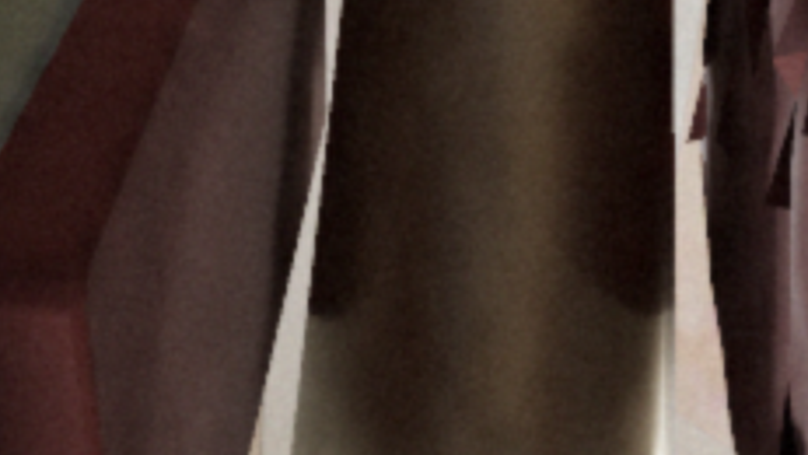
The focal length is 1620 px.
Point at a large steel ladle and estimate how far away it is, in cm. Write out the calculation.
Location: (498, 19)
Endpoints: (325, 160), (674, 160)
Size in pixels = 674 - 325 = 349 px
Actual size ≈ 1.5 cm
Depth = focal length * actual size / size in pixels = 1620 * 1.5 / 349 = 7.0 cm
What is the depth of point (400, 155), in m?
0.06
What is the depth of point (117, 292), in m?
0.04
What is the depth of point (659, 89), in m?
0.07
